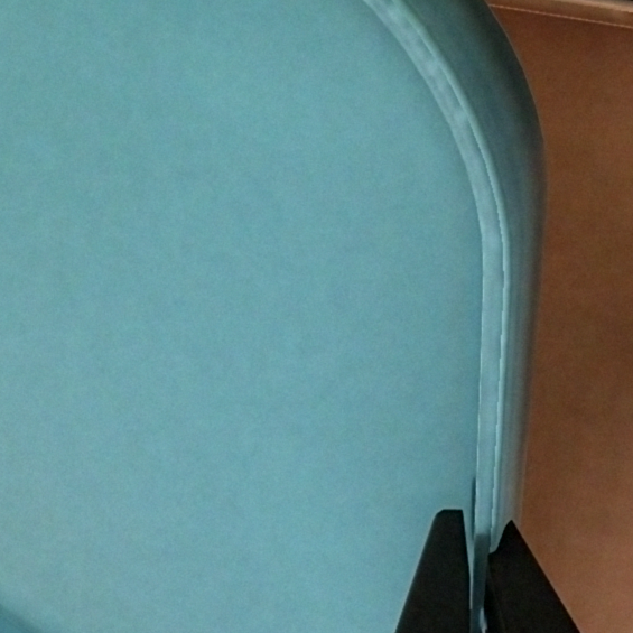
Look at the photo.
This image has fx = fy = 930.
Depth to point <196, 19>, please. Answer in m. Around 0.11 m.
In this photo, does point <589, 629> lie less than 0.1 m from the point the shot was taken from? No.
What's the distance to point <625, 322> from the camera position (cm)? Around 17 cm.
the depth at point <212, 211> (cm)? Around 12 cm.
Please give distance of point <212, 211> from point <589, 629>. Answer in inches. Around 6 in.
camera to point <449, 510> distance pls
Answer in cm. Around 11 cm.
